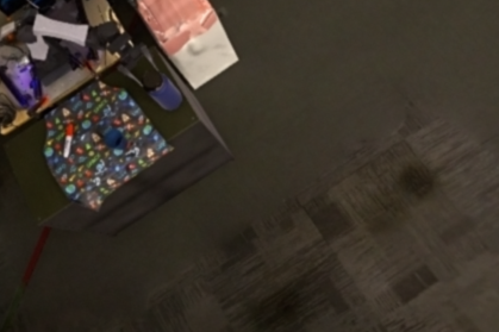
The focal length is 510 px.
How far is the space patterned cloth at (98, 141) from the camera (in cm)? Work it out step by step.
True span ≈ 43.6 cm
Edge pixels: (54, 177), (139, 108)
Span in the image = √((139 − 54)² + (177 − 108)²) = 109 px
Distance = focal length × true span ÷ span in the image = 510 × 43.6 ÷ 109 = 204.0 cm
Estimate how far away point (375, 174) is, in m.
2.472
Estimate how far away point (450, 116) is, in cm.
246.7
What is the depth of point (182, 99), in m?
2.003
